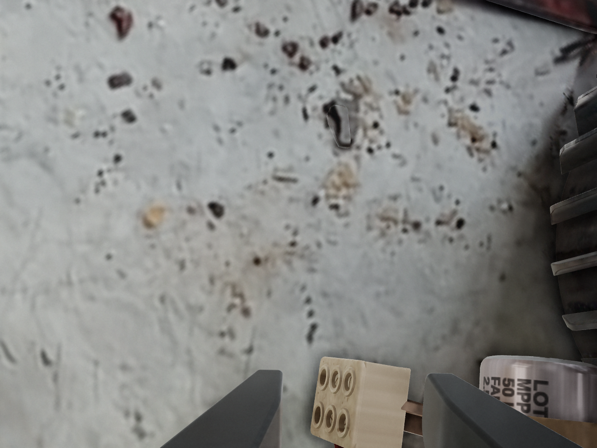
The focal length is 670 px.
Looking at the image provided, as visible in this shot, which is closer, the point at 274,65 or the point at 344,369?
the point at 344,369

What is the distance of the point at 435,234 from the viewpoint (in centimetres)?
18.5

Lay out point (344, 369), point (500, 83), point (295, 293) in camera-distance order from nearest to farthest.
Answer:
point (344, 369), point (295, 293), point (500, 83)

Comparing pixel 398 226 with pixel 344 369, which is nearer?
pixel 344 369

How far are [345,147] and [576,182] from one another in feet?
0.22

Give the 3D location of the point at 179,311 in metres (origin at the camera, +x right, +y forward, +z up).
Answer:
(-0.029, 0.164, -0.022)

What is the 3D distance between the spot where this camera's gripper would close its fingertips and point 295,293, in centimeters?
6.5

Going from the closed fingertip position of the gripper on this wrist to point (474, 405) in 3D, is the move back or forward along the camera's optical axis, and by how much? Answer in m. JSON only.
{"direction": "back", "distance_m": 0.018}

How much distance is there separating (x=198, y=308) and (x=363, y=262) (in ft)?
0.15

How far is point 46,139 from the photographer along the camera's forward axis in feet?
0.54

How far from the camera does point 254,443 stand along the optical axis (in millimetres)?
76

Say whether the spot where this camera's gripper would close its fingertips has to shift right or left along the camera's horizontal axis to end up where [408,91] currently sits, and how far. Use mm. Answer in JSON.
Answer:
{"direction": "right", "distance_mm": 23}

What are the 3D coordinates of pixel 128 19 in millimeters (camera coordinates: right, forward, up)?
(-45, 177, 54)

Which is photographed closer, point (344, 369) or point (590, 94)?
point (344, 369)

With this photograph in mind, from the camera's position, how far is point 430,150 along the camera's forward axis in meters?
0.19

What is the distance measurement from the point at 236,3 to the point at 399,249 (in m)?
0.08

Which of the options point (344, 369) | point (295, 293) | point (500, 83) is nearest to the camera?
point (344, 369)

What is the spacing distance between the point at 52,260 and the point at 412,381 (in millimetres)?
95

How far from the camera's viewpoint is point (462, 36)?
20.0 cm

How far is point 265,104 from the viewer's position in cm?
18.1

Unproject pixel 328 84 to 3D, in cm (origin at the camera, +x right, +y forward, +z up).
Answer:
(0.8, 18.7, 3.9)

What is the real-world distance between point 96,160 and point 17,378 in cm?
5.5

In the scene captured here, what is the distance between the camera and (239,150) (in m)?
0.18

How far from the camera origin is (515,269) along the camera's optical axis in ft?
0.62

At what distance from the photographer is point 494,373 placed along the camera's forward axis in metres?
0.16

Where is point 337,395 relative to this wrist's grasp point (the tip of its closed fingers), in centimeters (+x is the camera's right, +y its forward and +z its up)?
(0.0, 4.2, -1.0)

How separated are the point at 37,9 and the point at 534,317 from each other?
0.16m
